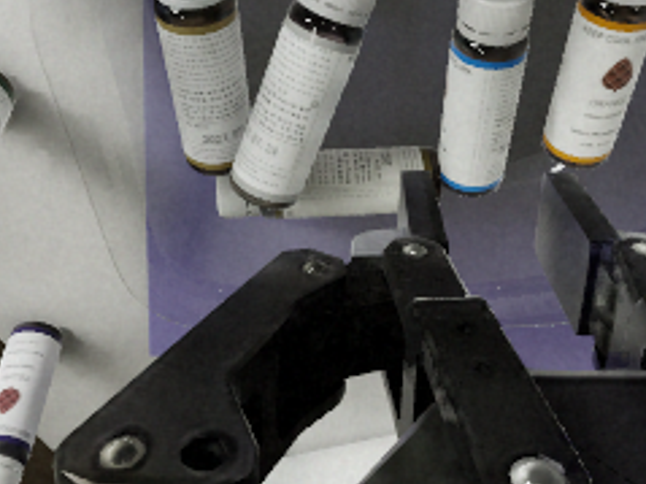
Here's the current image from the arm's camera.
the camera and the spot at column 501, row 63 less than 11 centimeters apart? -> no
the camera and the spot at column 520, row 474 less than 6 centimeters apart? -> no
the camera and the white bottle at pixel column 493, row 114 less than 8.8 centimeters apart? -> no
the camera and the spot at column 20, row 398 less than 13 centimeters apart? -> no
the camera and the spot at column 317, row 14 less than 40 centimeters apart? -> yes
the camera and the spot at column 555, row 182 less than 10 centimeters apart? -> no
